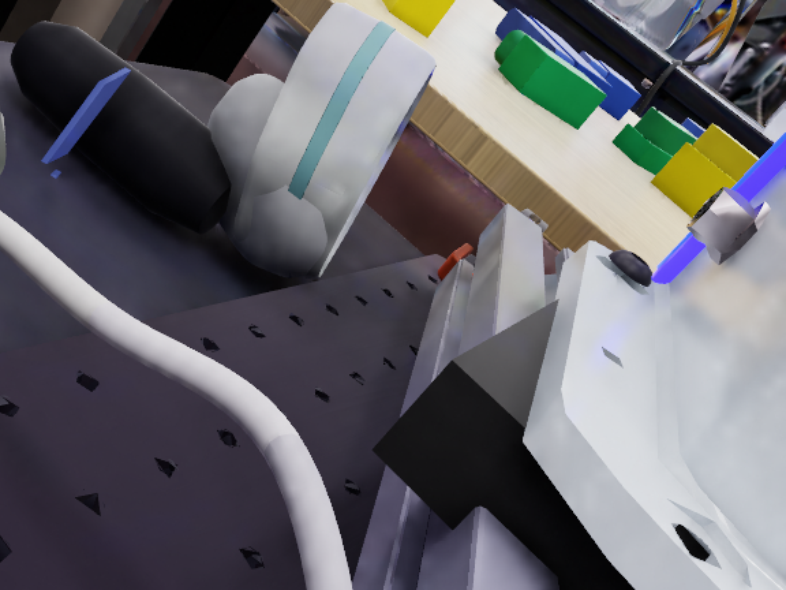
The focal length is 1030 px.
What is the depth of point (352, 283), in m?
0.360
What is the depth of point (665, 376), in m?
0.208
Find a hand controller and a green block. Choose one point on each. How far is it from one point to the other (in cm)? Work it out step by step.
Hand controller: at (307, 156), depth ≈ 30.7 cm
Green block: at (558, 92), depth ≈ 72.6 cm
Gap in the image plane ≈ 22.1 cm
Depth gap = 72.6 − 30.7 = 41.9 cm
Distance = √(gap in the image plane² + depth gap²) = √(22.1² + 41.9²) = 47.4 cm
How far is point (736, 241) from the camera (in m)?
0.241
